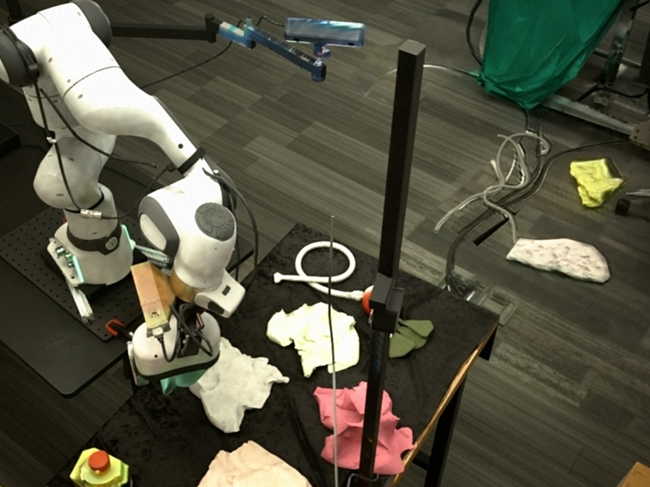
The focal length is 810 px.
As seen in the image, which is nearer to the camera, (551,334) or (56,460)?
(56,460)

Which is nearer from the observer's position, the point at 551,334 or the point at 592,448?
the point at 592,448

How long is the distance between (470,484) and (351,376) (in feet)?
3.237

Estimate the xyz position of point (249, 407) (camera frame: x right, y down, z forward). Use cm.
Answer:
(-16.5, 35.7, 177.1)

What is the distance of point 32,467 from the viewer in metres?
2.625

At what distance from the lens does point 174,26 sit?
2028 mm

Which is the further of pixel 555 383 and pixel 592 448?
pixel 555 383

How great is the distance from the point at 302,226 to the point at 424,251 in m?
1.246

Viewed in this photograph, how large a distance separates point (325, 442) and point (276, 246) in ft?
1.970

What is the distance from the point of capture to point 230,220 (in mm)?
1320

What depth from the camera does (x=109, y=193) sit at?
71.27 inches

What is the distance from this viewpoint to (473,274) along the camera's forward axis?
324.5cm

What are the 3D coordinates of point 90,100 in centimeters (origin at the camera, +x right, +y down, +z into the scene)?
(-38.5, -23.4, 133.4)

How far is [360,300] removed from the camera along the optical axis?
2000mm

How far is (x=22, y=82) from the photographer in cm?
141.1

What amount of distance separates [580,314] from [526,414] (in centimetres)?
53.0

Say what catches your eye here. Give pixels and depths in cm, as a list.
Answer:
- pale yellow green cloth (307, 323): 193.4 cm
- white cloth (233, 396): 177.9 cm

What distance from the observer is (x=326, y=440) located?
5.571 feet
